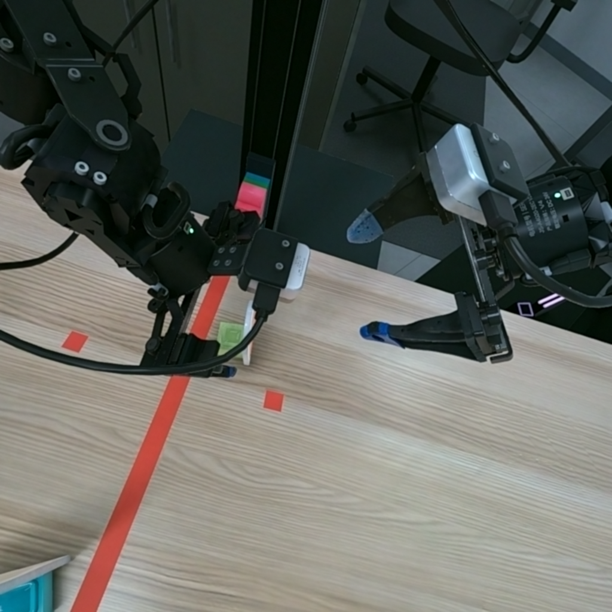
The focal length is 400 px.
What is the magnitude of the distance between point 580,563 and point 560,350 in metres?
0.248

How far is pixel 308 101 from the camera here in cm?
100.4

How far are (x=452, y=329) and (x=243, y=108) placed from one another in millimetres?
1024

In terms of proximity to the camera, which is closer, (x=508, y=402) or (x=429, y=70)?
(x=508, y=402)

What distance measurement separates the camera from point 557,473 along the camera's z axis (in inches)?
18.04

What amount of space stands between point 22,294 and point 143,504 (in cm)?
25.8

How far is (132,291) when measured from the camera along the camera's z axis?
0.454m

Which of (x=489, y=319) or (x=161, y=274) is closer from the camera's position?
(x=489, y=319)

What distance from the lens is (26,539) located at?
0.337 meters

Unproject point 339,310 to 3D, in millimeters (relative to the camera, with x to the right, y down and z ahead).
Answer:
(41, 6, 497)

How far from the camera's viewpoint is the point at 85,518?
1.153 feet

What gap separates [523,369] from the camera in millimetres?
512

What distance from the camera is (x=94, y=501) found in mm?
358

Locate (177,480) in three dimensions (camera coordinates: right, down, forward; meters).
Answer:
(-0.122, 0.167, 0.379)

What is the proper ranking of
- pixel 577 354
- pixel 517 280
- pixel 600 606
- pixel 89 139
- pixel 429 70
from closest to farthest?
pixel 89 139 → pixel 600 606 → pixel 577 354 → pixel 517 280 → pixel 429 70

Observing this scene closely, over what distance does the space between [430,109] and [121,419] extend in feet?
6.138

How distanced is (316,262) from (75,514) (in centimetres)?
36.7

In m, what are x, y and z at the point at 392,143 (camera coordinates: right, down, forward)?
(0.395, -0.739, 1.803)

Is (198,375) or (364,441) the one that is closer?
(198,375)

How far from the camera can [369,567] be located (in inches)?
14.89

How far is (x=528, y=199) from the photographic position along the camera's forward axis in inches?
9.82

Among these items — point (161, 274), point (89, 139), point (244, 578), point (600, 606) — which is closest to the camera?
point (89, 139)

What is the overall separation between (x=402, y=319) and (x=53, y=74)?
420 millimetres
